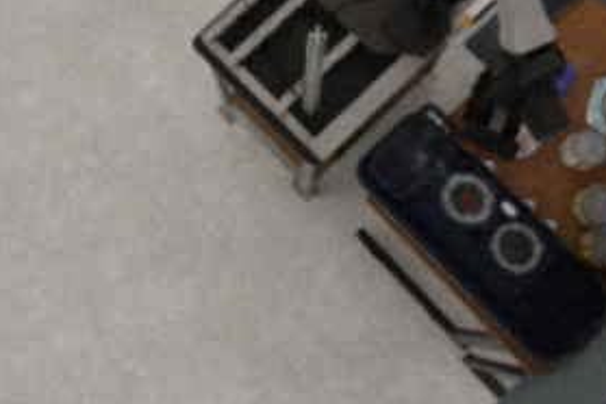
[request] Estimate the physical length of the dark blue toy stove from the picture.
[reply] 46 cm.
[request] What's the range from the camera to the light blue cloth?
[reply] 147 cm.
[request] What's the minimum gripper opening that fits around the dark blue toy stove?
[reply] 19 cm.
